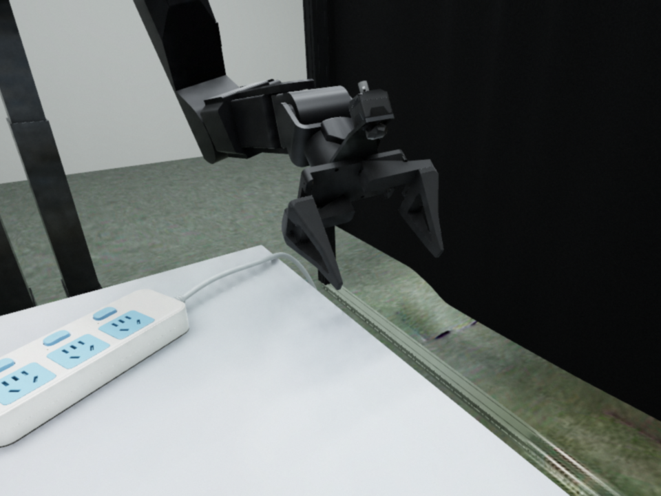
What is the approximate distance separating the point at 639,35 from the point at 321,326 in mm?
787

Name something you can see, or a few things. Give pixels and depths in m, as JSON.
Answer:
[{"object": "white power strip", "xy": [5, 408], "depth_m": 0.315}]

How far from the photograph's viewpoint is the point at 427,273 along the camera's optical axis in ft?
4.586

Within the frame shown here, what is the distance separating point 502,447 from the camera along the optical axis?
0.945 feet

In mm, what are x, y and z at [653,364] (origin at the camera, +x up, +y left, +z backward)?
(-246, -685, -840)

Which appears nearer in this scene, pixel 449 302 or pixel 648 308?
pixel 648 308

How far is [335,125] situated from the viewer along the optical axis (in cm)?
39.7

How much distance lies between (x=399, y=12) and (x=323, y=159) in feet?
3.368

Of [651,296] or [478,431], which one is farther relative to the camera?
[651,296]

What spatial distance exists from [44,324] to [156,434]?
218mm

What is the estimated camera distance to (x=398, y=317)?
1.675m

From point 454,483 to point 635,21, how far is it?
0.864m

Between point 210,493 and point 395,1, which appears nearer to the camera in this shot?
point 210,493

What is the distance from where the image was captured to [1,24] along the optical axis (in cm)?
60.8

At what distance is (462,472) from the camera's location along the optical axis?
0.273m

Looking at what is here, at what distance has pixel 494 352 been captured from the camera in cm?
145.1

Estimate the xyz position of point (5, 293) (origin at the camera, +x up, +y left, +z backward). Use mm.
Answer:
(-70, 497, -710)

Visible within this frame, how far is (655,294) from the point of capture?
0.805 metres
